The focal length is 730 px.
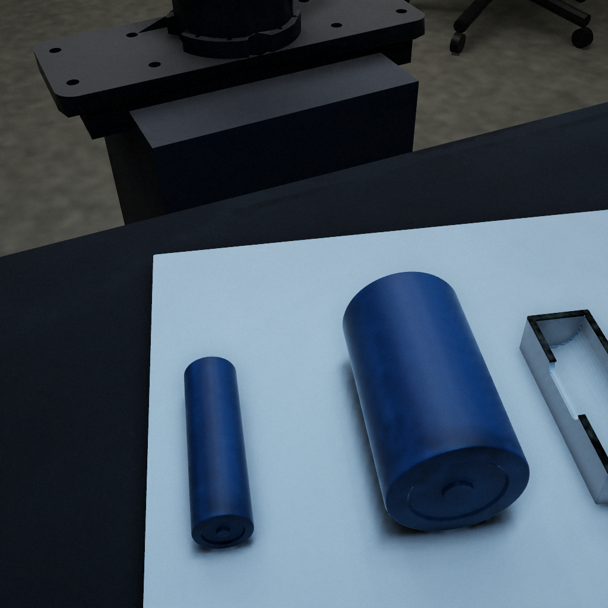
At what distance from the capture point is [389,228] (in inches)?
10.85

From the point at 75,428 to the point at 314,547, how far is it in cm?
8.0

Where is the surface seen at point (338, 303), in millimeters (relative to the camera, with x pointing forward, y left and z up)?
(235, -11, 0)

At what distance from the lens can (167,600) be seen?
6.44 inches

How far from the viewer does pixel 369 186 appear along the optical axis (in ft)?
0.975

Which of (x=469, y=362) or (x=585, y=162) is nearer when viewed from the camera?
(x=469, y=362)

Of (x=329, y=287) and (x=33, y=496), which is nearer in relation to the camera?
(x=33, y=496)

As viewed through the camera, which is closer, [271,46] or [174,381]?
[174,381]

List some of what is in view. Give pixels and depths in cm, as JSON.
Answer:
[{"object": "blue rod", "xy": [230, 503], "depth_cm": 16.5}, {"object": "large blue cylinder", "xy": [425, 348], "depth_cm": 17.3}]

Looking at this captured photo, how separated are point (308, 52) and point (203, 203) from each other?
0.096 m

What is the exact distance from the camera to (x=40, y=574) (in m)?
0.176

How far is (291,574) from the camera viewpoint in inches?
6.60

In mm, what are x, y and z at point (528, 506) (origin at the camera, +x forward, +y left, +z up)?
(179, -55, -50)

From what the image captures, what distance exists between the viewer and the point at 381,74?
37.4cm

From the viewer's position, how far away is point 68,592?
0.172 m

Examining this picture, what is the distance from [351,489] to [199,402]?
4.5cm

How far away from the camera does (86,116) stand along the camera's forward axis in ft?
1.124

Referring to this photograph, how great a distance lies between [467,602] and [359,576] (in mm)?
25
